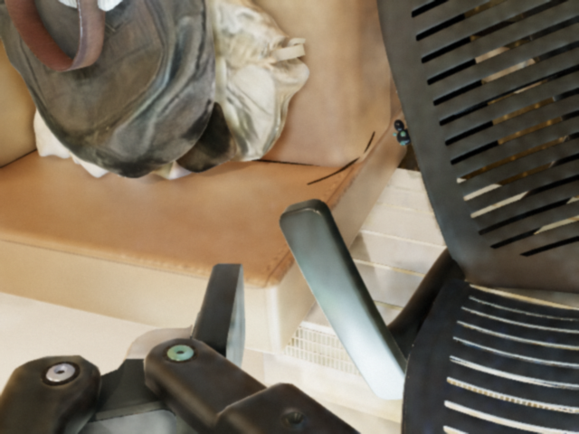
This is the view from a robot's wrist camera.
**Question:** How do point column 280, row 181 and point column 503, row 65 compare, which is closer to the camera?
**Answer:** Point column 503, row 65 is the nearer one.

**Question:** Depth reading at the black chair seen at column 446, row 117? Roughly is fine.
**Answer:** The depth is 78 centimeters.

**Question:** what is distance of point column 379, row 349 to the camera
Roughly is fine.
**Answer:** I'd estimate 66 centimeters.

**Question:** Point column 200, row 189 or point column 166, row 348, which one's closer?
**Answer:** Point column 166, row 348, by the look of it.

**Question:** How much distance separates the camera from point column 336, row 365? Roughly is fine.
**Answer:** I'd estimate 84 centimeters.

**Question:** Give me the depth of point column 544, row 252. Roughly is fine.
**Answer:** Close to 83 centimeters.

